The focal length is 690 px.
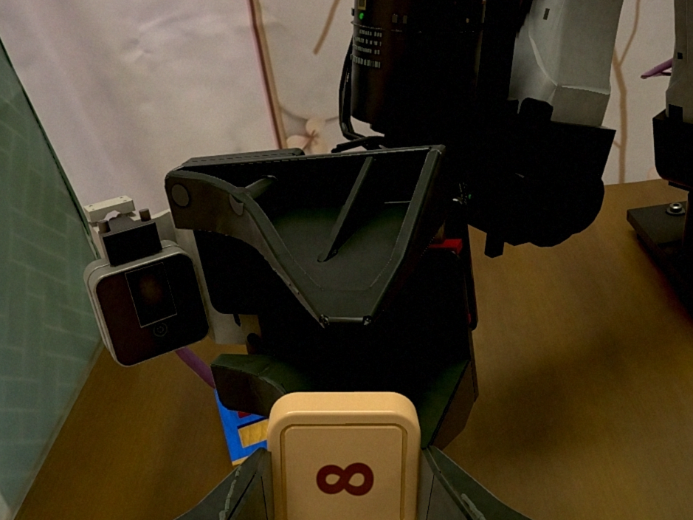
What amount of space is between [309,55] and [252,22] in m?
0.065

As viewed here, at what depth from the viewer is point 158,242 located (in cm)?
28.1

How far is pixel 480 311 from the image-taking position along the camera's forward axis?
580mm

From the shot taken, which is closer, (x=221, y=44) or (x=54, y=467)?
(x=54, y=467)

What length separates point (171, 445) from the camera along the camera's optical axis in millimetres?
503

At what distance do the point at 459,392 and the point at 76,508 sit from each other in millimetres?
350

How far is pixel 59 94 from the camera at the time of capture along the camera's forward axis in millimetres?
654

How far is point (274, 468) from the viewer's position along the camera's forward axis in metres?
0.127

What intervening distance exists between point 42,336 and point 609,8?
0.454 meters

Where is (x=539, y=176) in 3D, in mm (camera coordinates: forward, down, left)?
(322, -39, -90)

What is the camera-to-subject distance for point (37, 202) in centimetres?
56.8

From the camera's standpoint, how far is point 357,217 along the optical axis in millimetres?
203

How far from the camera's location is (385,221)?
0.204m

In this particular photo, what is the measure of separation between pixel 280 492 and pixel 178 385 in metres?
0.453

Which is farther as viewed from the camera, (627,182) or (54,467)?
(627,182)

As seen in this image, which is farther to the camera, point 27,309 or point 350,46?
point 27,309

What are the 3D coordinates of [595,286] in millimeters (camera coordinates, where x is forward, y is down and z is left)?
(585, 22, -211)
